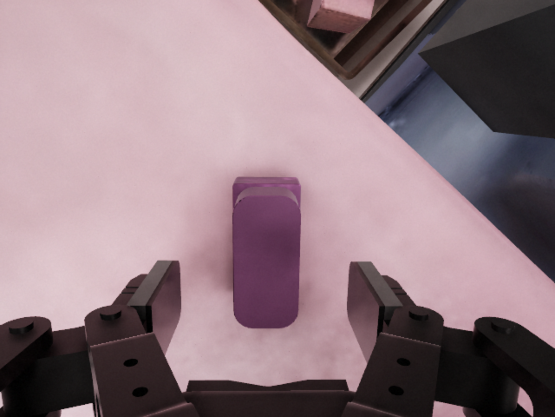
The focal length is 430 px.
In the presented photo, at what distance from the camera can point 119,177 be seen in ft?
0.69

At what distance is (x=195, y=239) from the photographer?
218 mm

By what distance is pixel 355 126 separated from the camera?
207 mm

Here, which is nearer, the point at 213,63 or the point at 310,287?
the point at 213,63

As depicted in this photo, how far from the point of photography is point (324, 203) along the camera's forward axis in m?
0.22

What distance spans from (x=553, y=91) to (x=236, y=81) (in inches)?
11.66

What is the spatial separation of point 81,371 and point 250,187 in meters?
0.11

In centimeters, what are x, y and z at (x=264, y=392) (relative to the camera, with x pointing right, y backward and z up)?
(-0.2, -7.9, -3.4)

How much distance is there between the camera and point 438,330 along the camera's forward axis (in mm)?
100

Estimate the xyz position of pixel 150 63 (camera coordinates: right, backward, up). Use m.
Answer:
(-0.059, -0.198, 0.067)

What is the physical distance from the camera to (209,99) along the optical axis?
20.3 centimetres

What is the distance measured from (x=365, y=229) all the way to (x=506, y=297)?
8.7 centimetres

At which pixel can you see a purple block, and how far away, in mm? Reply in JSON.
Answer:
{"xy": [274, 256], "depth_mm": 180}

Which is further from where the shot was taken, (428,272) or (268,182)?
(428,272)

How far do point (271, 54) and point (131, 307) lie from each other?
0.448 feet

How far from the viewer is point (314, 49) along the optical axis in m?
0.66

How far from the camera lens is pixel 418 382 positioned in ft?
0.24

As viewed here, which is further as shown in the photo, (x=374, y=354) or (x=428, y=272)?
(x=428, y=272)
